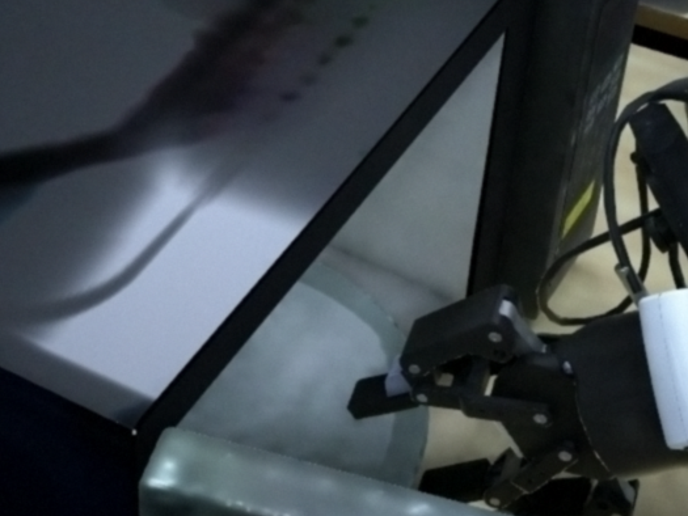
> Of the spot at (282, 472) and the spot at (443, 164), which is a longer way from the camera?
Of the spot at (282, 472) and the spot at (443, 164), the camera is farther from the spot at (443, 164).
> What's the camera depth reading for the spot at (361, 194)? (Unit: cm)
The distance from the camera to the spot at (361, 194) is 76.3 centimetres.
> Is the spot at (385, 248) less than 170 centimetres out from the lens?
Yes
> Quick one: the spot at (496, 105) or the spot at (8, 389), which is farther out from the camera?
Of the pair the spot at (8, 389) and the spot at (496, 105), the one farther out is the spot at (496, 105).
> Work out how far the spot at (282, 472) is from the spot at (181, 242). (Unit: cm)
The spot at (181, 242) lies at a distance from the spot at (282, 472) of about 12.0 centimetres.
